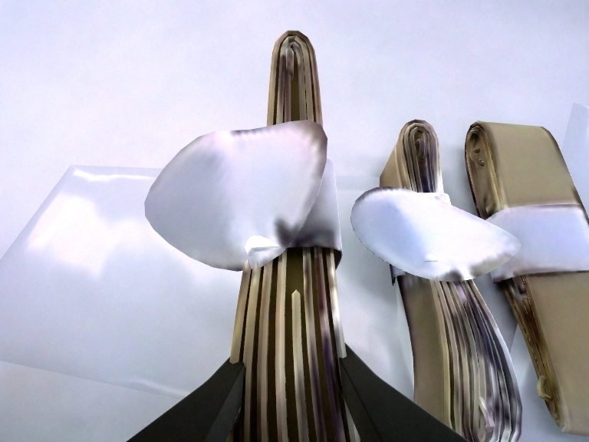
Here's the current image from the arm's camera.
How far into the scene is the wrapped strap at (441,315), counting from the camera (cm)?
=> Its depth is about 14.8cm.
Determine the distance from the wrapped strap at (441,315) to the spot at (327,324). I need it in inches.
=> Around 3.4in.
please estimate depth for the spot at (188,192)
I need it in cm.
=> About 10.3cm.
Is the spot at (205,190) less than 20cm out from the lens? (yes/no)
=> Yes
